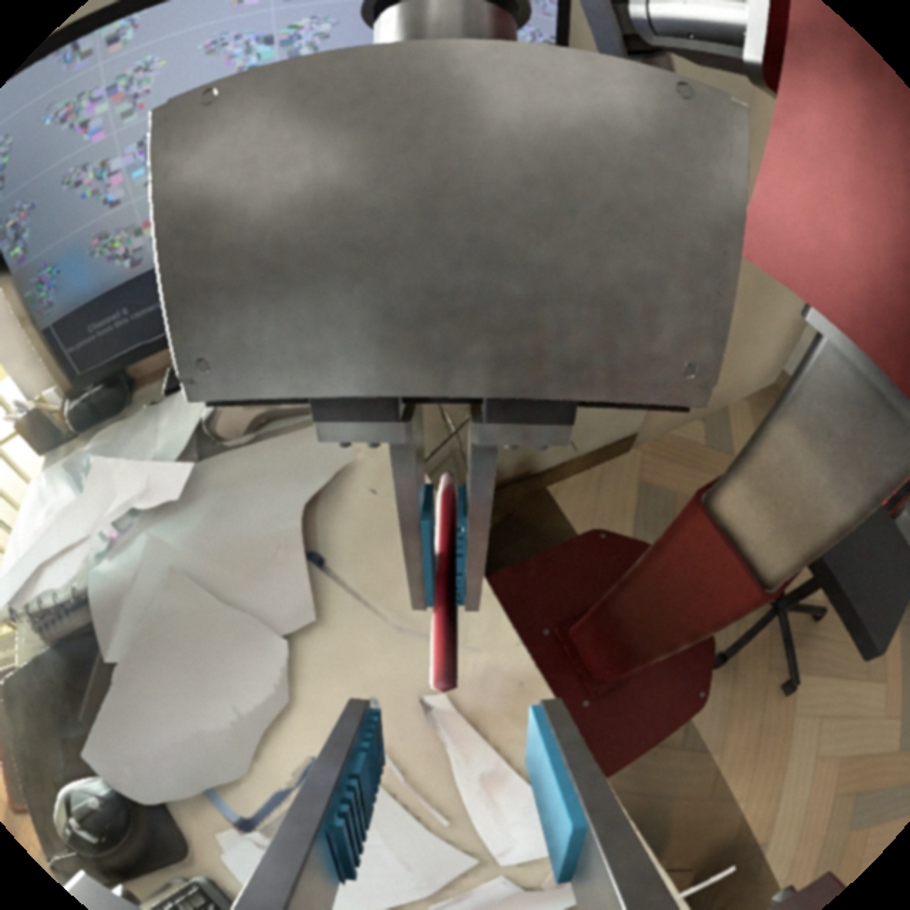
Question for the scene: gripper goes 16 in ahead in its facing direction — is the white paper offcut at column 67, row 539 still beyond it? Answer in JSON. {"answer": false}
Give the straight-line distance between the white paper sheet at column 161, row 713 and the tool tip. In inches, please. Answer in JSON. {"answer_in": 11.5}
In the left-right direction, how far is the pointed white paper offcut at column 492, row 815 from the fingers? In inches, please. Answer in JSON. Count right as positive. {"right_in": 1.0}
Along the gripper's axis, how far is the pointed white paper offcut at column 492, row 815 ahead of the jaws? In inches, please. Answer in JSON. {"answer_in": 4.6}
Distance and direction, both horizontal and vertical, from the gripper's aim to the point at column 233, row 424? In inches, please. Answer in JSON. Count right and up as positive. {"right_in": -9.2, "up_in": 5.0}
